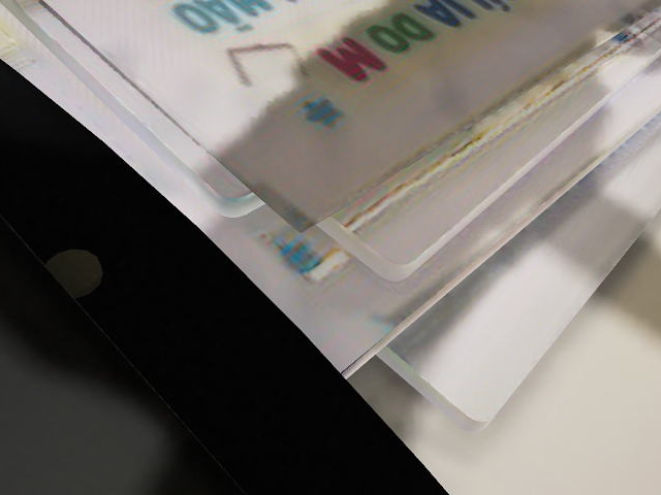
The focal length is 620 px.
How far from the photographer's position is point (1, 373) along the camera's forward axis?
0.279 ft

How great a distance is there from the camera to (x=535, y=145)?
0.594ft

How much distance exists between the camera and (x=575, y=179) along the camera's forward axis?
7.41 inches

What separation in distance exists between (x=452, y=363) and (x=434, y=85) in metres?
0.08

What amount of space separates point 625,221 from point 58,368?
6.78 inches

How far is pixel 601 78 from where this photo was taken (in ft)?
0.69

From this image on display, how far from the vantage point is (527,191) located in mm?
177

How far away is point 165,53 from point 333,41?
0.159 feet

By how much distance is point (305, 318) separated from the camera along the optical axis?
139 mm

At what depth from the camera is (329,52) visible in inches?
7.10

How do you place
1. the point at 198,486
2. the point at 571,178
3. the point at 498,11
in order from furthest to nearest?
the point at 498,11 → the point at 571,178 → the point at 198,486

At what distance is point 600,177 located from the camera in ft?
0.68

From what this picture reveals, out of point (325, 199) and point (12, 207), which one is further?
point (325, 199)

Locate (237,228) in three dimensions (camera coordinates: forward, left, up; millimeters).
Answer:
(152, 23, 5)

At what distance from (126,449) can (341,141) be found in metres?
0.10

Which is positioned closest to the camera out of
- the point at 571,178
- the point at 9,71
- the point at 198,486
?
the point at 198,486

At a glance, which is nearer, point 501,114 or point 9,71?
point 9,71

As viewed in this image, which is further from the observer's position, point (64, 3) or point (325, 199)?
point (64, 3)

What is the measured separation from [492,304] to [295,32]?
3.82 inches

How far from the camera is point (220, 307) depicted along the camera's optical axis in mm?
109

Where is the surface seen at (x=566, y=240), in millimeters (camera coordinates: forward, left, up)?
(185, -71, 2)

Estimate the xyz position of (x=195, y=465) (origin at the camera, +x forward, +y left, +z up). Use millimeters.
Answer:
(81, 17, -28)

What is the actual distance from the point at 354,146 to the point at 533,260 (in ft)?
0.21
